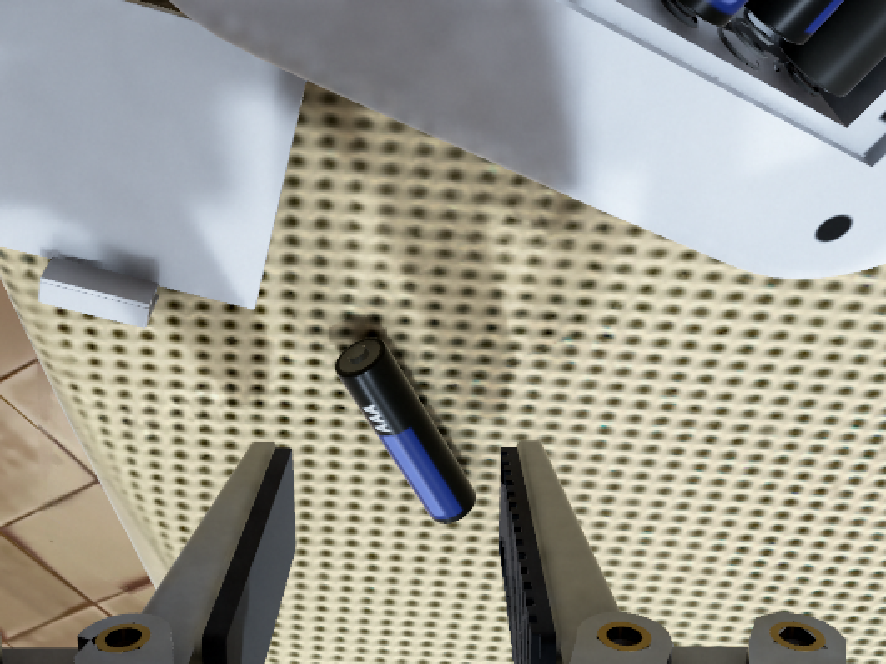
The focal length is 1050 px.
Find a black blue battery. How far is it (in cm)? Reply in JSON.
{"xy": [409, 421], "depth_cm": 19.7}
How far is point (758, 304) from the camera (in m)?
0.188
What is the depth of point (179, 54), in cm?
16.0
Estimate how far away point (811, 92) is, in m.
0.122
